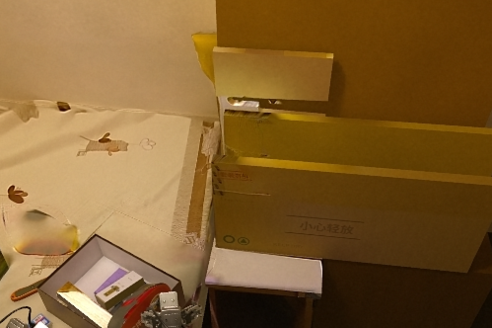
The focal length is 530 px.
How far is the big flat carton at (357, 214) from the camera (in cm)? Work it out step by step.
Physical size ≈ 83.2 cm
Endpoints: (213, 203), (489, 225)
Size in the image = √((489 − 213)² + (225 − 203)²) = 277 px
Depth = focal length × physical size / size in the image = 530 × 83.2 / 277 = 159.2 cm
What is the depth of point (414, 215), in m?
1.594
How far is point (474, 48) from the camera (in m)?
1.536
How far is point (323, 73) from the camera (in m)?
1.603
